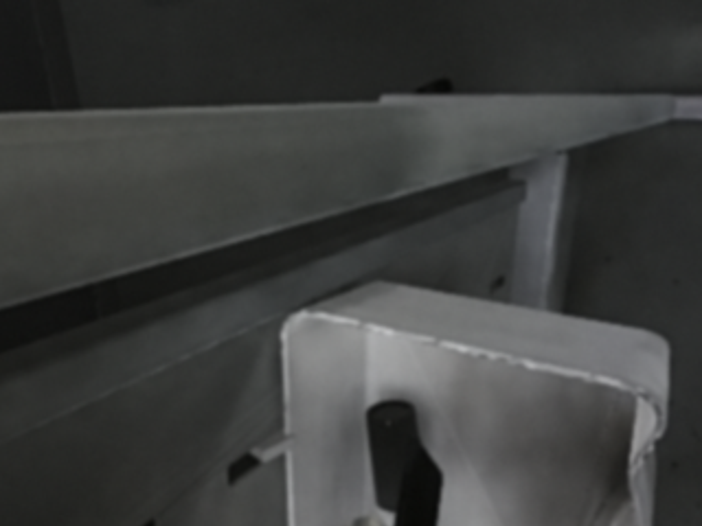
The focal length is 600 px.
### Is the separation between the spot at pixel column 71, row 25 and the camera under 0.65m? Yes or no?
No

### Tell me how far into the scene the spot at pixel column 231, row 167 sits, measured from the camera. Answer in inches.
It's 3.8in away.

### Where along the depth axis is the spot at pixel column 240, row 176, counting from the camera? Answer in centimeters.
Maybe 9.8cm.

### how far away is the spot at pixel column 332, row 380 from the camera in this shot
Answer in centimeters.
16.8cm.

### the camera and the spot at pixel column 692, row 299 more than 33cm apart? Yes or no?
Yes

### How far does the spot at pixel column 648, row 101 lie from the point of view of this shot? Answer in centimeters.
41.4cm or so.

